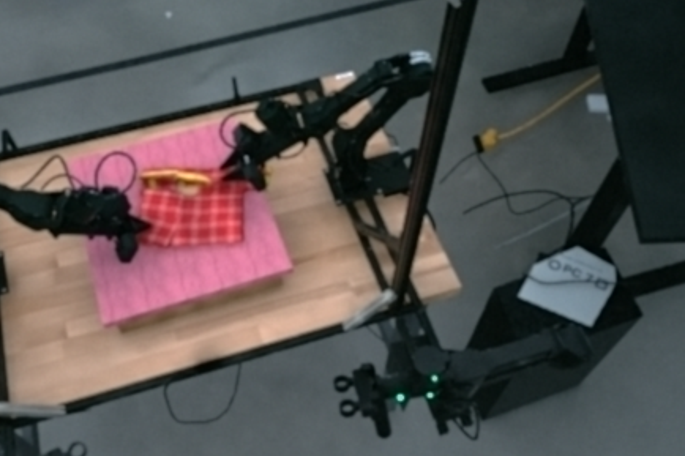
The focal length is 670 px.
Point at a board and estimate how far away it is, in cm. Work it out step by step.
Pixel: (160, 280)
Endpoints: (94, 287), (280, 236)
Size in the image = √((280 - 94)² + (287 - 236)²) = 193 px
Real size ≈ 42.4 cm
Distance from the camera = focal length · real size / size in the image = 670 · 42.4 / 193 = 147.2 cm
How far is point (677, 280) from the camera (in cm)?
256.3
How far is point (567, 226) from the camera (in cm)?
275.0
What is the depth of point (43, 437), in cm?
230.5
